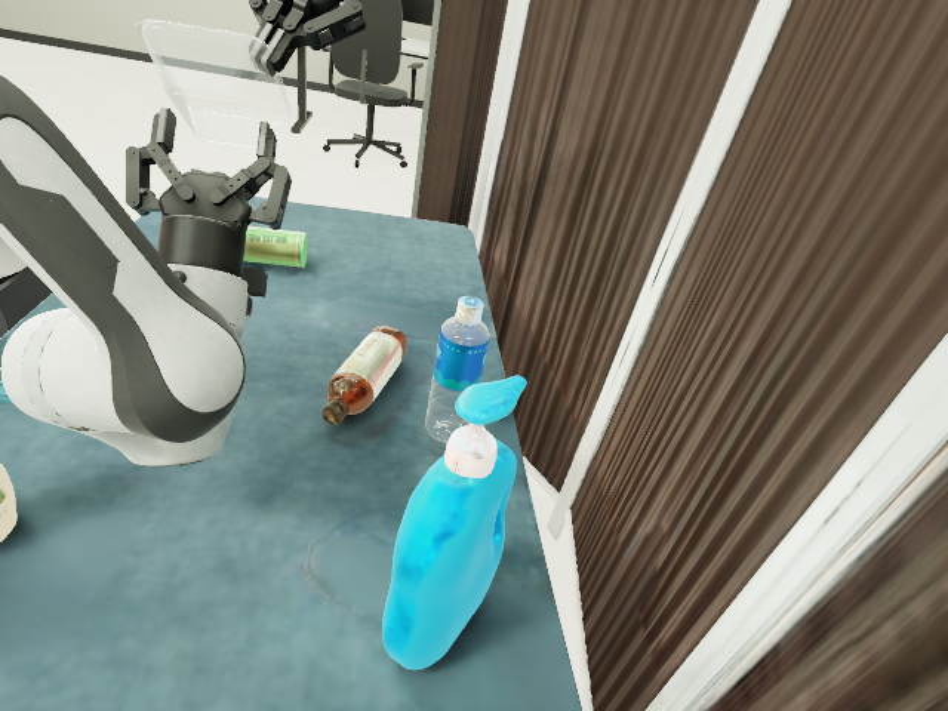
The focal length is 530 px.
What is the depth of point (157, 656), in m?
0.462
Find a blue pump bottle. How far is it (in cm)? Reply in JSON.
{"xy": [439, 566], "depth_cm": 37.8}
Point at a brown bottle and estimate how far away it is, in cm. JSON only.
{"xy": [363, 365], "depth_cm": 74.1}
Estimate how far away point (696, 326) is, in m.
0.894
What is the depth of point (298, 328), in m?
0.888
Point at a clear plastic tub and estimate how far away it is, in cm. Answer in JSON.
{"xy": [218, 70], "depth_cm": 48.5}
